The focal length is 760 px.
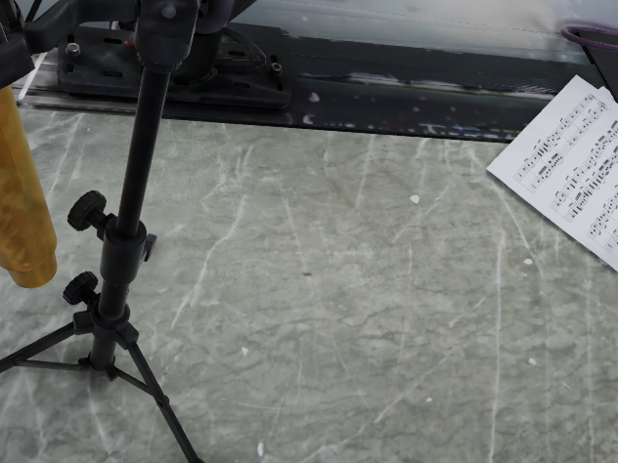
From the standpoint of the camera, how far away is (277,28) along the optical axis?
72.5 centimetres

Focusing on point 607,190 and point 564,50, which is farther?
point 564,50

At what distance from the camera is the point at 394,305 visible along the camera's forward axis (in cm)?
58.3

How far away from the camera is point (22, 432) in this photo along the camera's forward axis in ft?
1.466

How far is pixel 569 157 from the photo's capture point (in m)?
0.742

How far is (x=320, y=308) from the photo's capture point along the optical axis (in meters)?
0.561

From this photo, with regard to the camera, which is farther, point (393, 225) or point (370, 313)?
point (393, 225)

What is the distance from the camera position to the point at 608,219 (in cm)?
70.9

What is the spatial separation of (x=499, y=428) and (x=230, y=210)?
0.822 ft

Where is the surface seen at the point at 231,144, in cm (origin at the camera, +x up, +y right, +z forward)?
(7.3, -6.5, 62.8)

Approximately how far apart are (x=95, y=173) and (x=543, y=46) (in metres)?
0.530

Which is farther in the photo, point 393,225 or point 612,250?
point 612,250

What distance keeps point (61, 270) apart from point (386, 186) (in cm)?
28.3

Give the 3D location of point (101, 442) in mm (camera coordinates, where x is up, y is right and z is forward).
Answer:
(-128, -126, 458)

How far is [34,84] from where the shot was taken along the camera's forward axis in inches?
23.62

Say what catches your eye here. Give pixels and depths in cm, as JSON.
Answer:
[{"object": "black microphone stand", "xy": [162, 20], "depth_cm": 24.7}]

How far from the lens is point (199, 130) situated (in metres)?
0.627

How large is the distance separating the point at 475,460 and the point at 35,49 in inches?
16.24
